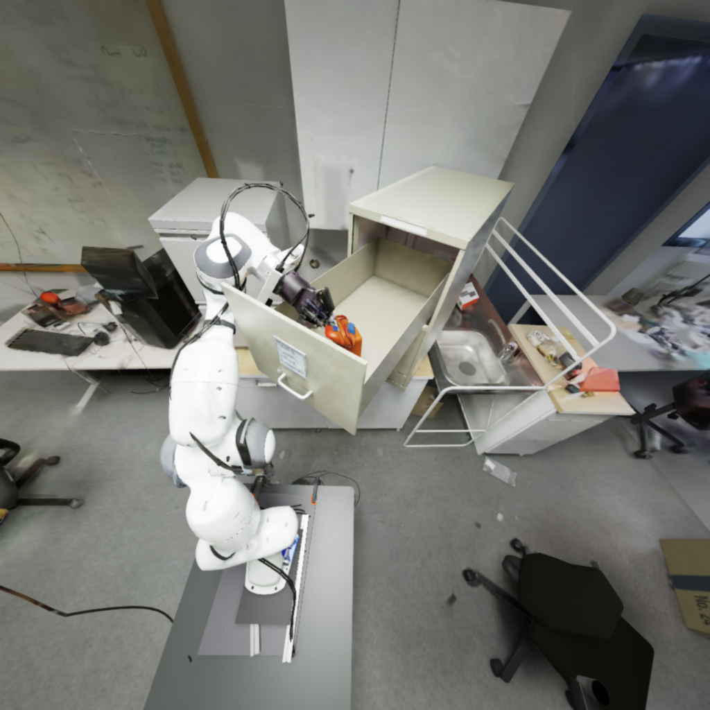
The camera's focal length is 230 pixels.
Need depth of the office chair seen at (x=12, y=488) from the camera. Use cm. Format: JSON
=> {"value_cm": 119.8}
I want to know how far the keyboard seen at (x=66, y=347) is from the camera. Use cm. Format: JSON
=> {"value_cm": 144.9}
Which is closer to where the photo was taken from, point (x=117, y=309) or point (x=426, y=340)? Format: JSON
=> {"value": "point (x=426, y=340)"}
